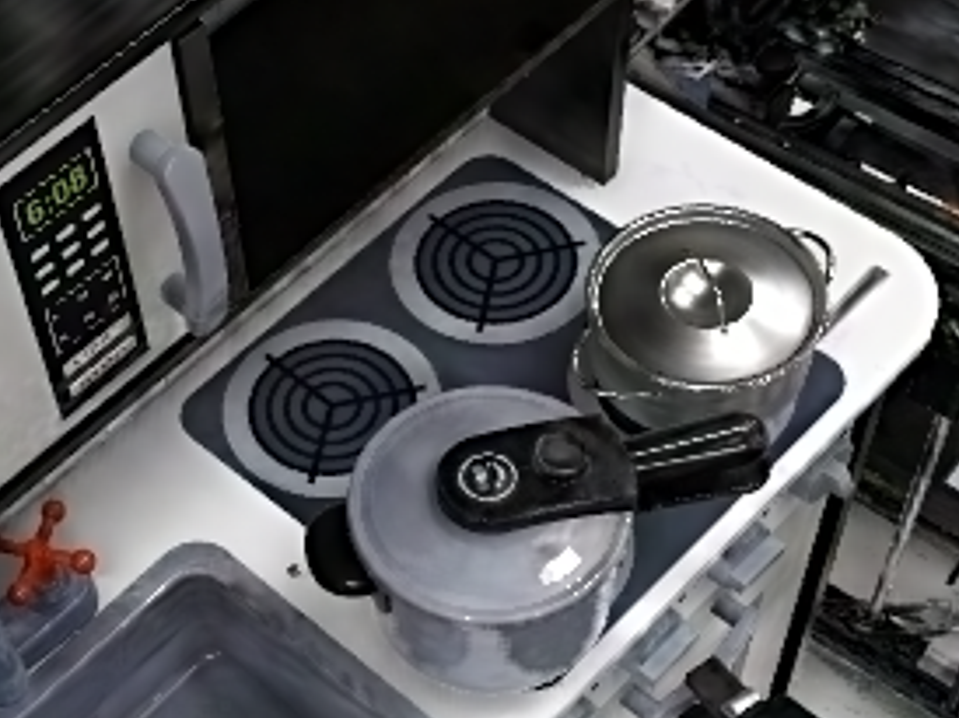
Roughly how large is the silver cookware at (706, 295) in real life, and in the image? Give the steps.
Actual size ≈ 12.0 cm
Edge pixels: (584, 295), (828, 295)
Size in the image = 828 − 584 = 244 px
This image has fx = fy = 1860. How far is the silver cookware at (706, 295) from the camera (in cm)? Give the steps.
Depth = focal length × actual size ÷ size in the image = 1860 × 12.0 ÷ 244 = 91.5 cm
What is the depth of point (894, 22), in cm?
122.8
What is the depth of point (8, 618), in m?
0.924
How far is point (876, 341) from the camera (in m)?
0.983
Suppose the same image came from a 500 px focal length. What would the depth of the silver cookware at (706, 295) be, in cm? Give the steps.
Depth = focal length × actual size ÷ size in the image = 500 × 12.0 ÷ 244 = 24.6 cm
